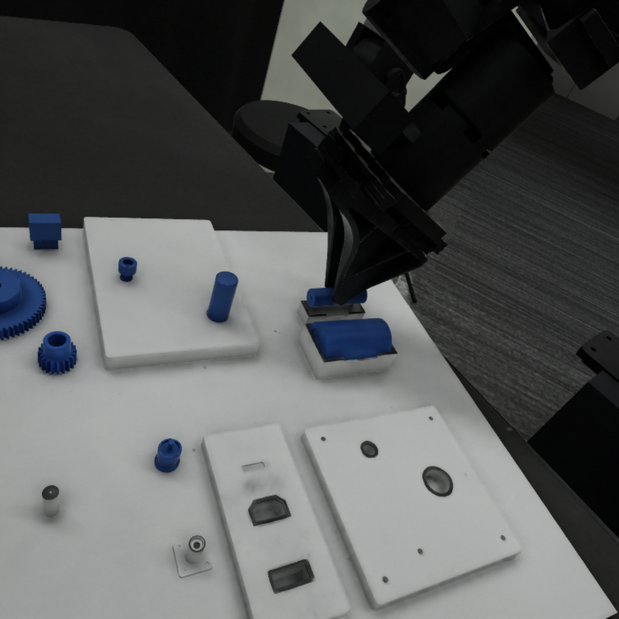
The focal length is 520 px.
Query: Along the viewing direction, how far away is the thin blue rod at x=326, y=294? I need it in cm.
Result: 41.8
Query: Say whether the spot at x=188, y=463 is located less than 40 cm from the camera that shot this.
Result: yep
Query: Guess how far the small blue gear at x=60, y=345 is from the lens. I need it in cm.
Result: 33.5
Query: What's the as-the-crow-flies distance from the thick blue cylinder at x=330, y=335 to the blue peg at x=226, y=288? I need it in cm.
Result: 8.2
Query: Depth estimate for the spot at x=7, y=431, please. I need it in cm.
Result: 29.4
Query: Say which is nearer to the lens: the blue peg at x=226, y=288 or the spot at x=0, y=54.
Result: blue peg at x=226, y=288
Query: Say which is more distant from the camera: the thick blue cylinder at x=330, y=335 or the spot at x=269, y=218.
Result: spot at x=269, y=218
Query: Find the difference in distance from the camera, the spot at x=213, y=169 versus the spot at x=278, y=357. I need it in cm.
Result: 18.2
